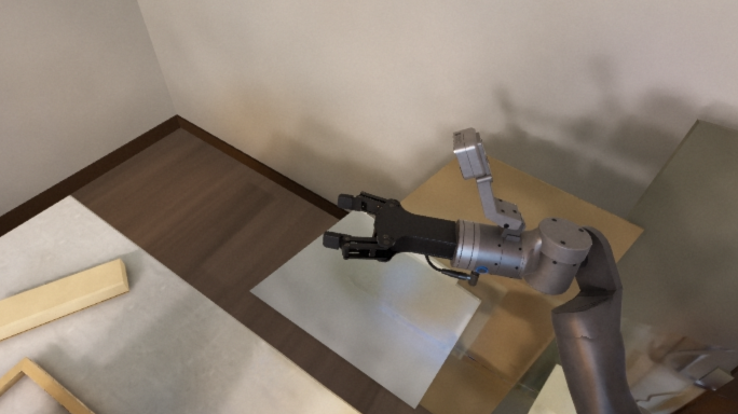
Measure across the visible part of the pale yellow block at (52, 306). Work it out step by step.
True size ≈ 5.6 cm
Opposite edges: (45, 284), (57, 320)
Size in the image = √((57 - 45)² + (320 - 284)²) = 38 px
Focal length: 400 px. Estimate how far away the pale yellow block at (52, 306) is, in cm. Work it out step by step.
Distance = focal length · true size / size in the image = 400 · 5.6 / 38 = 58.9 cm
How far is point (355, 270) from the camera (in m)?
1.192
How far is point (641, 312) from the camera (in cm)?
85.9
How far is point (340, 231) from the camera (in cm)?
115.8
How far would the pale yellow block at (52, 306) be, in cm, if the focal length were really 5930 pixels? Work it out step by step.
Distance = focal length · true size / size in the image = 5930 · 5.6 / 38 = 873.9 cm
